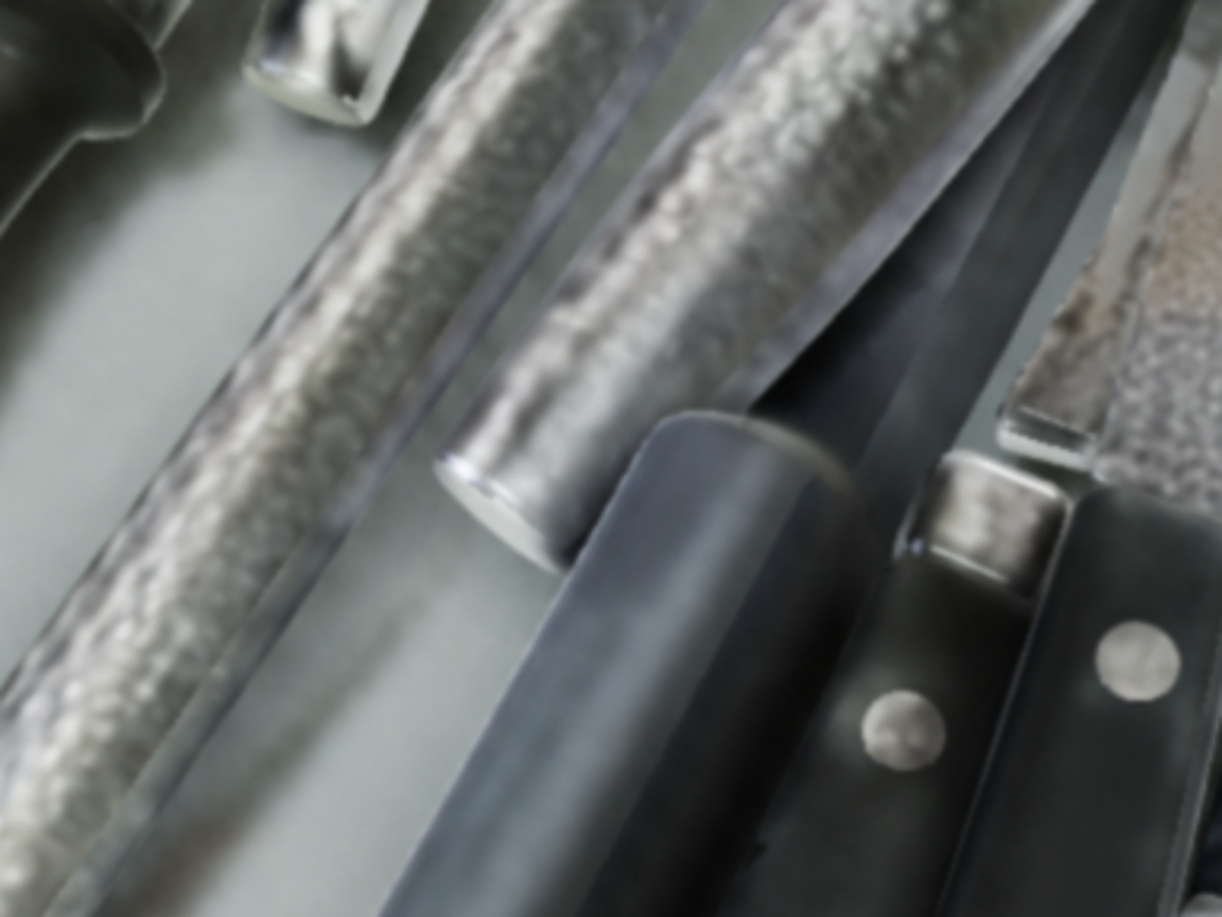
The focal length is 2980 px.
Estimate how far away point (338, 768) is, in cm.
28.0
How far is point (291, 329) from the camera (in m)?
0.274
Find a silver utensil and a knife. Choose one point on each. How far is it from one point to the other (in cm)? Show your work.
Silver utensil: pixel (300, 409), depth ≈ 26.8 cm
Knife: pixel (806, 912), depth ≈ 25.6 cm
Difference across the image ≈ 6.2 cm
Depth difference = 26.8 - 25.6 = 1.2 cm
Straight-line distance = sqrt(difference across the image^2 + depth difference^2) = sqrt(6.2^2 + 1.2^2) = 6.3 cm
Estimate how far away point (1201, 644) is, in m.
0.267
